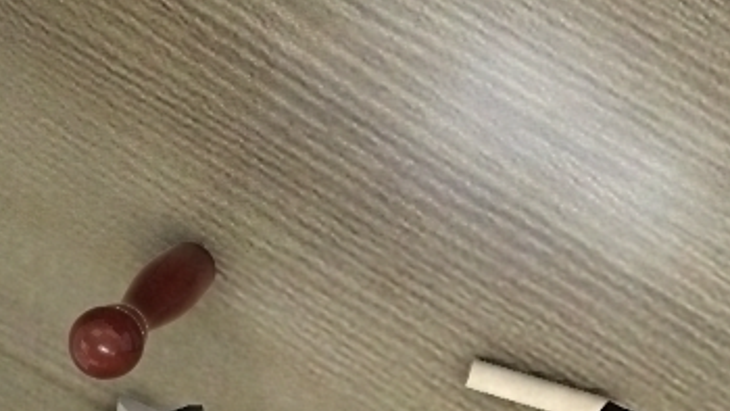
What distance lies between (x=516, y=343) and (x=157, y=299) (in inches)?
4.23

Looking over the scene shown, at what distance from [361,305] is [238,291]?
0.038 meters

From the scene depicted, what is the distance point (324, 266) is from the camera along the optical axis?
0.282 meters

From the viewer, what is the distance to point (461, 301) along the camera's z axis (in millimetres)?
279

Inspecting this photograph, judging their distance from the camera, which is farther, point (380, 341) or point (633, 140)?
point (380, 341)

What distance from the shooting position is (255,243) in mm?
283

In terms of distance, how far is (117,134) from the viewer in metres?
0.282

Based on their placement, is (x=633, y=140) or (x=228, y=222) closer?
(x=633, y=140)

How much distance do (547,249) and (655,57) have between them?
0.062 m

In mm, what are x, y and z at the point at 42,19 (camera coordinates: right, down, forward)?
(-94, -54, 277)

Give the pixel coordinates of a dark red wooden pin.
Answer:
[96, 347]

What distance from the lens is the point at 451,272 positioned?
10.93 inches

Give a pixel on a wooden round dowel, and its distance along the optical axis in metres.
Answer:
[587, 405], 0.272 metres

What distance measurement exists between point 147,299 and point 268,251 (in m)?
0.050

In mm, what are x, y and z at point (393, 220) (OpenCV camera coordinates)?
(8, 4, 277)

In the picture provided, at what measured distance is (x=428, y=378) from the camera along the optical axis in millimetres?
286

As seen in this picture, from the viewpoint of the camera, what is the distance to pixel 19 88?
282 mm

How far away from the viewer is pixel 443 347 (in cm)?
28.3
